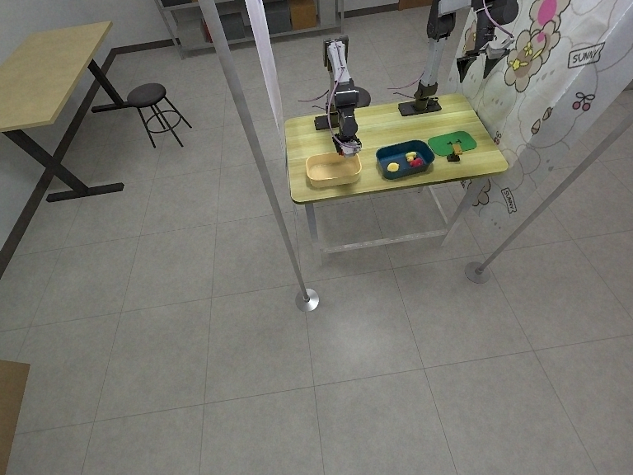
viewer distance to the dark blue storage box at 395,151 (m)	1.3
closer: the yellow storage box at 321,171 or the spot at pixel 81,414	yellow storage box at 321,171
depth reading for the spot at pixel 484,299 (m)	1.6
